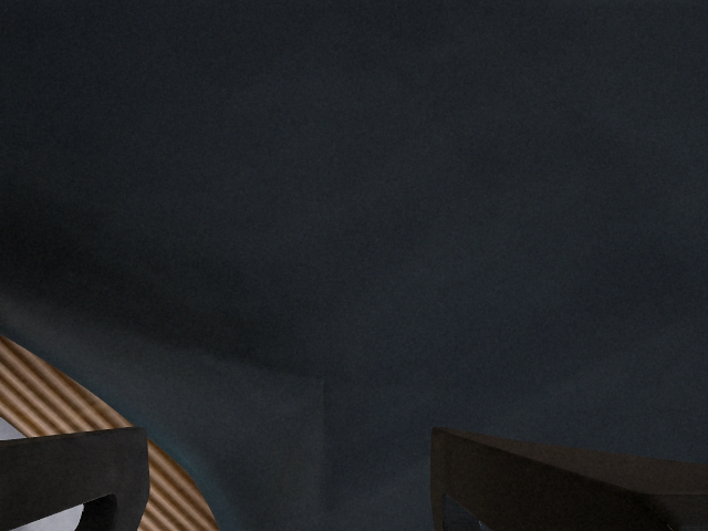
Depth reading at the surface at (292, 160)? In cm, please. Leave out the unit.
12.7
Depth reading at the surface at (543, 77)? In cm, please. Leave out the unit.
11.4
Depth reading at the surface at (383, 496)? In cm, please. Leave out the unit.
17.1
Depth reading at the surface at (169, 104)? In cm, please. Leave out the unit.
12.4
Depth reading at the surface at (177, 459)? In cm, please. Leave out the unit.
20.2
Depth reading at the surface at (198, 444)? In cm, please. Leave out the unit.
18.5
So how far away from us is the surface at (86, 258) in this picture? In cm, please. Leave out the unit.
14.2
